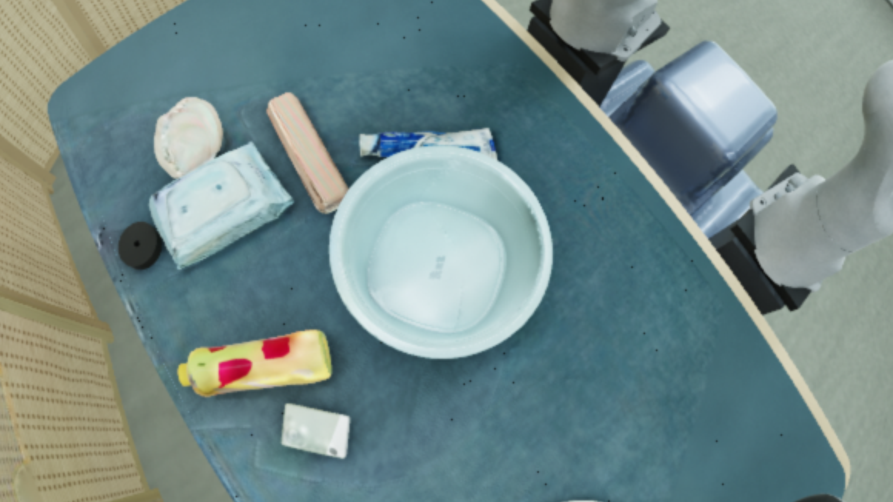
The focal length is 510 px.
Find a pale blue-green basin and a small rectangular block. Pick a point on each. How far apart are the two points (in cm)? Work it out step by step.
Pale blue-green basin: at (441, 230), depth: about 66.6 cm
Small rectangular block: at (317, 433), depth: about 55.6 cm
Offset across the image: about 28.2 cm
Depth offset = 66.6 - 55.6 = 11.0 cm
Total distance = sqrt(offset across the image^2 + depth offset^2) = sqrt(28.2^2 + 11.0^2) = 30.3 cm
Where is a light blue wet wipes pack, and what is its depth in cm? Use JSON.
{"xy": [199, 204], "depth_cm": 59.9}
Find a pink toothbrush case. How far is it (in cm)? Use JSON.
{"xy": [279, 110], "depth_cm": 68.3}
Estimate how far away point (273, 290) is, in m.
0.628
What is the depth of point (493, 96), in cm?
74.7
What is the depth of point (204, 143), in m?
0.620
